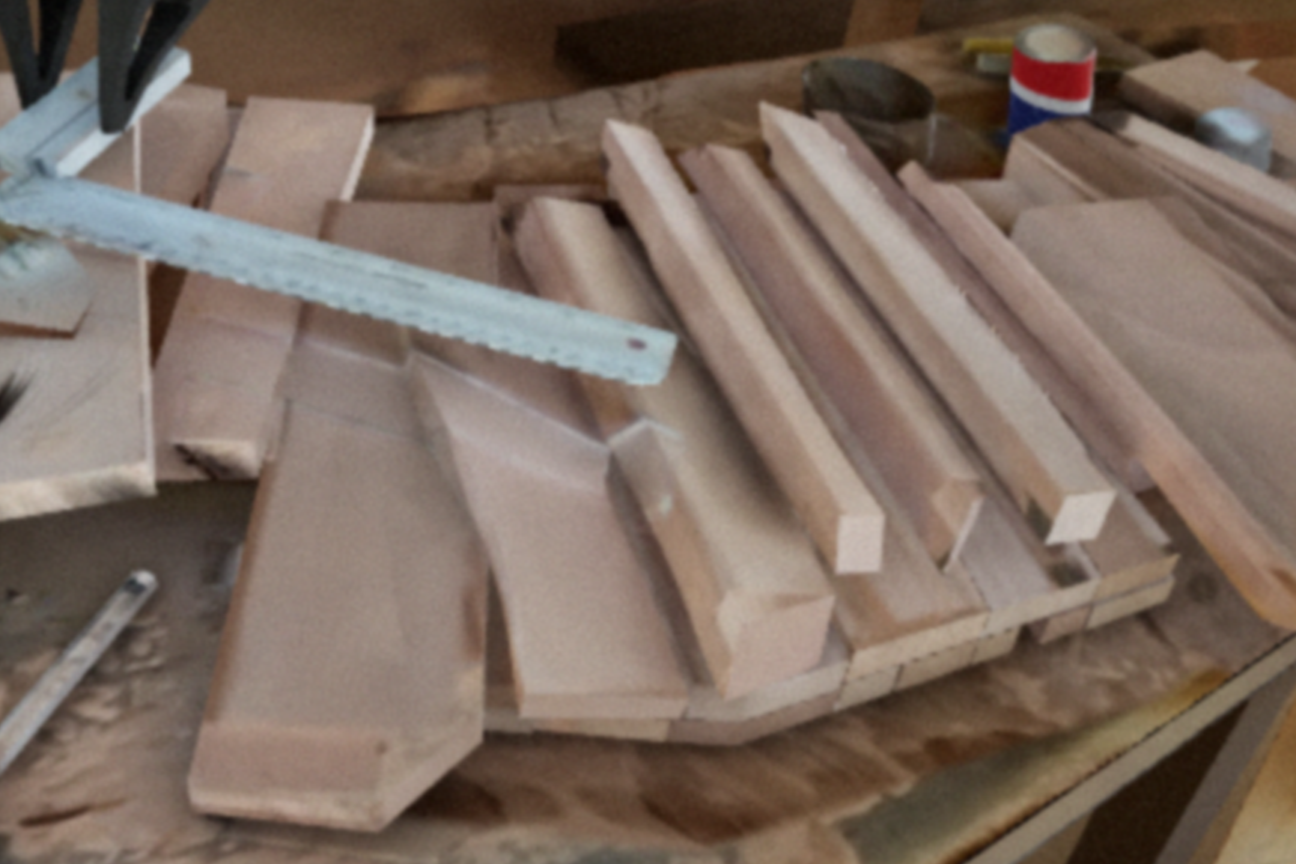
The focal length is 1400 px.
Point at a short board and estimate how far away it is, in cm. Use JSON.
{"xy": [347, 478], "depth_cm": 55.3}
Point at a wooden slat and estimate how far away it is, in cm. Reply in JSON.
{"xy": [612, 645], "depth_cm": 50.5}
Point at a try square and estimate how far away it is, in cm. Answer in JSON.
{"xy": [43, 141], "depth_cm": 57.4}
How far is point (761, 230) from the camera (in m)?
0.71
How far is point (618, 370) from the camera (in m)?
0.54
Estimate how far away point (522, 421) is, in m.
0.58
